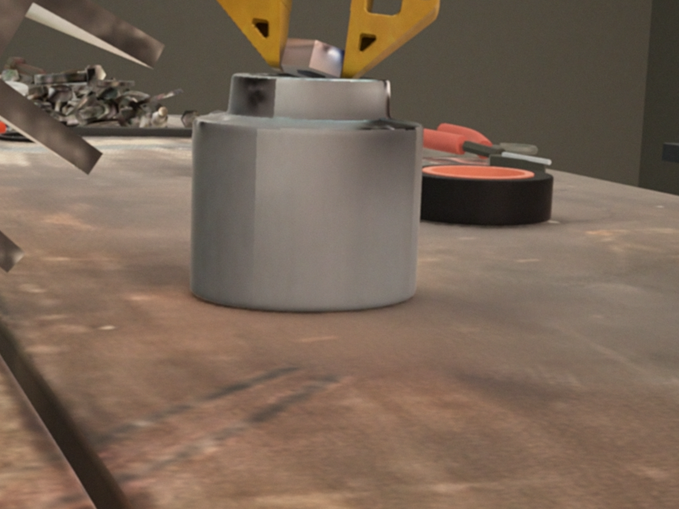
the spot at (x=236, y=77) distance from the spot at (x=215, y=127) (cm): 2.0
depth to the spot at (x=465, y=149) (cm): 86.1
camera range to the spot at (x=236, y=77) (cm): 40.0
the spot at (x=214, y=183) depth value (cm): 39.2
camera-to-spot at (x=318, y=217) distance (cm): 38.6
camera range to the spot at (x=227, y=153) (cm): 38.7
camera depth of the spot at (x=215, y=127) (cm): 38.9
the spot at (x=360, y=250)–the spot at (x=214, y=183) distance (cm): 4.8
